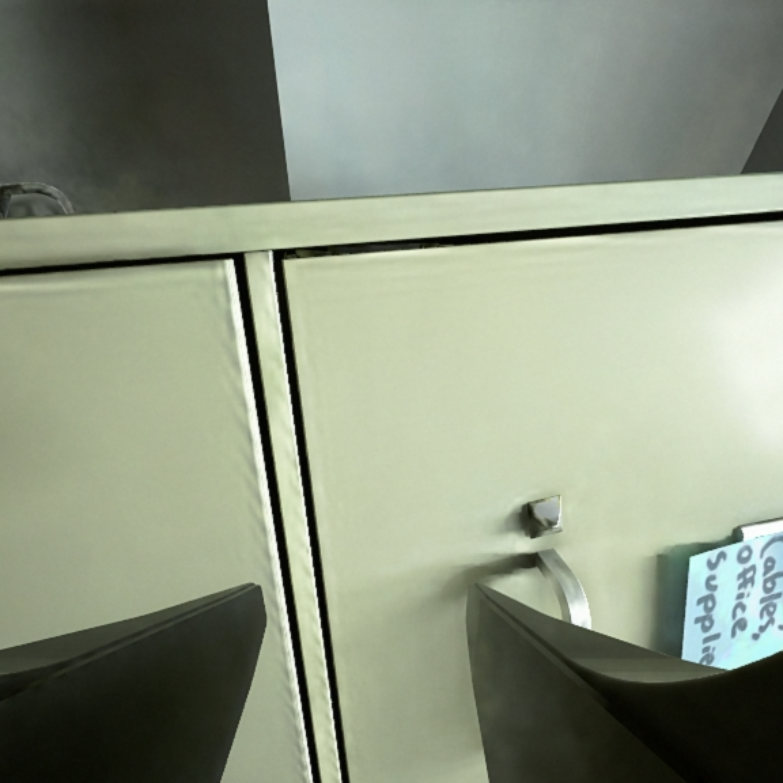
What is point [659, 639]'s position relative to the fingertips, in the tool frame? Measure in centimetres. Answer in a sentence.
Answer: Move 12.6 cm to the right, 13.3 cm down and 8.7 cm forward.
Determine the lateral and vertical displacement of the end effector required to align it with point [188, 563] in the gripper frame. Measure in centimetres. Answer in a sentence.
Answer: To line the gripper up with point [188, 563] in its own frame, it should move 6.7 cm to the left and 5.0 cm down.
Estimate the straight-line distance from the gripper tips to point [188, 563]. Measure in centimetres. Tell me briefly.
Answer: Estimated at 10.1 cm.
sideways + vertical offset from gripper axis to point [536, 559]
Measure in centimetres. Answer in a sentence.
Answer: The alignment correction needed for point [536, 559] in the end effector's frame is 6.3 cm to the right and 8.0 cm down.
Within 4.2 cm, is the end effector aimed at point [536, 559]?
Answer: Nope.
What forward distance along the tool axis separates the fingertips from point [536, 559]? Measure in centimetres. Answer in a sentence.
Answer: I'd say 8.7 cm.
